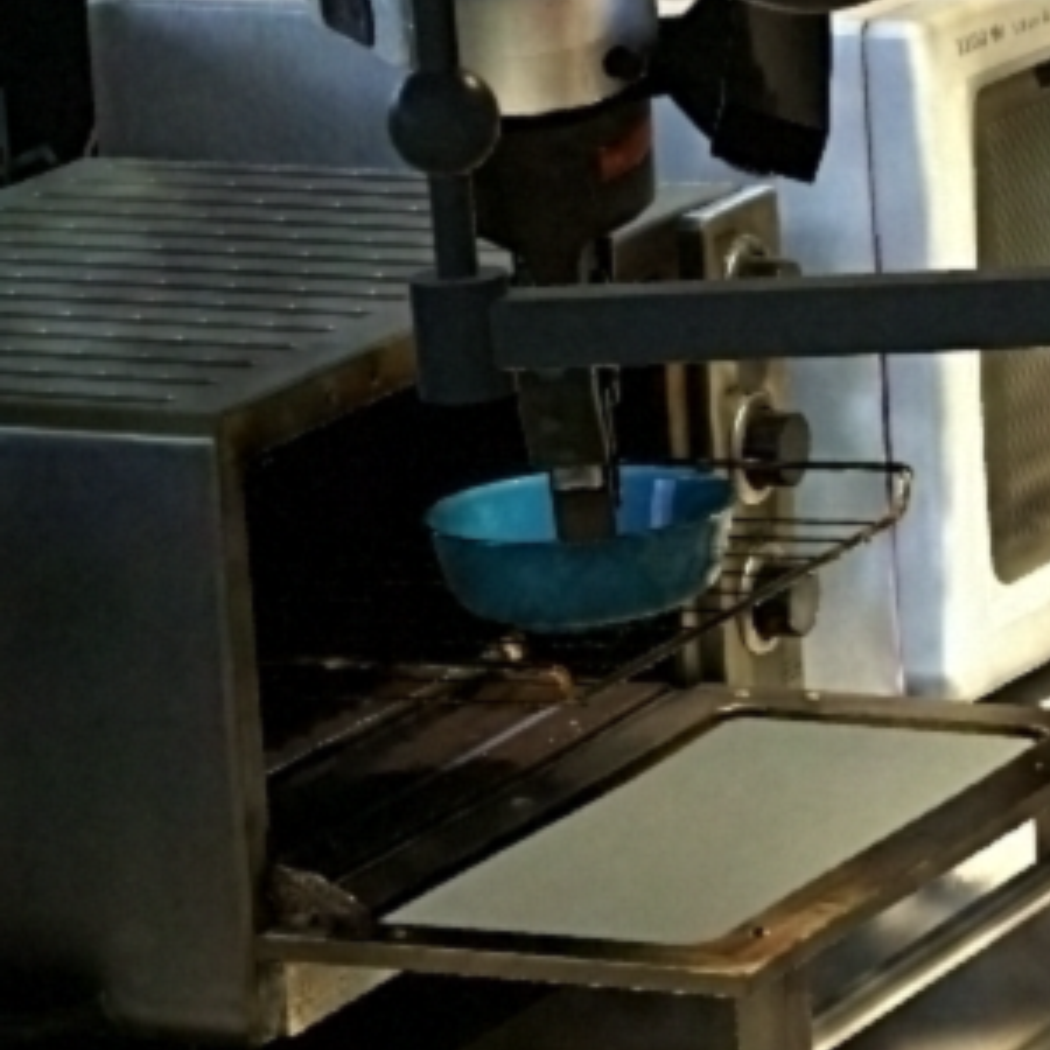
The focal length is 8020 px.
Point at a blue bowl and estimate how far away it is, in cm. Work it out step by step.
Pixel: (659, 509)
Endpoints: (441, 563), (727, 538)
Size in the image = √((727 - 441)² + (563 - 538)²) = 287 px
True size ≈ 10.3 cm
Depth = focal length × true size / size in the image = 8020 × 10.3 / 287 = 287.8 cm
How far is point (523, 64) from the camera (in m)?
2.717
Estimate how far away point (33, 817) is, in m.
2.819
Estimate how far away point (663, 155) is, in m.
3.231
